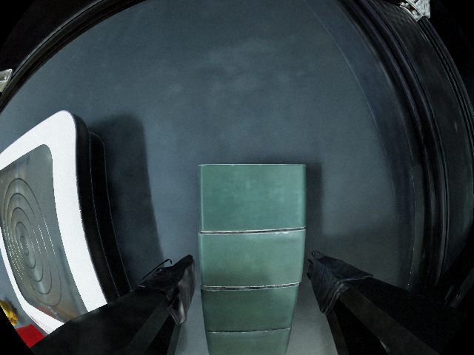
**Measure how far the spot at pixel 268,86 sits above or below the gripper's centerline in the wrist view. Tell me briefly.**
3.1 in up in the wrist view.

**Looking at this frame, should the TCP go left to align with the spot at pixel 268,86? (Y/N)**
N

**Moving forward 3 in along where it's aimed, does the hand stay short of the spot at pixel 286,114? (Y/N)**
N

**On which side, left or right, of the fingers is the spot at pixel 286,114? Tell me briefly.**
Confirmed: right.

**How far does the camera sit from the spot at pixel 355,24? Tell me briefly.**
4.0 in from the camera.

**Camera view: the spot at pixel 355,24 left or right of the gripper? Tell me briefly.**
Right.

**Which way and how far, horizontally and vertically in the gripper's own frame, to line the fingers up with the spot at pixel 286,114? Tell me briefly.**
Move the gripper 0.8 in right and 2.5 in up.

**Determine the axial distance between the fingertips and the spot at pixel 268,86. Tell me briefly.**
Something like 1.9 in.

